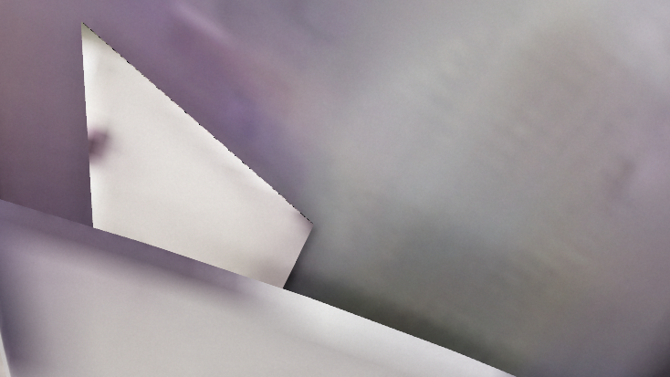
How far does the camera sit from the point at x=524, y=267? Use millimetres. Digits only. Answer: 149
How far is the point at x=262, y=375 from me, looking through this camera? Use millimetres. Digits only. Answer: 67
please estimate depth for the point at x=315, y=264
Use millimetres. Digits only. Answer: 147
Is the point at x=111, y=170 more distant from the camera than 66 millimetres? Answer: Yes
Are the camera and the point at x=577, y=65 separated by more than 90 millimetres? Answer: Yes
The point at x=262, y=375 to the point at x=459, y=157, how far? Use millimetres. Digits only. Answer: 84
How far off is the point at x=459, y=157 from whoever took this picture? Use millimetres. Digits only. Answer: 138
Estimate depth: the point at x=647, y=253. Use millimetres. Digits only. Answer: 148
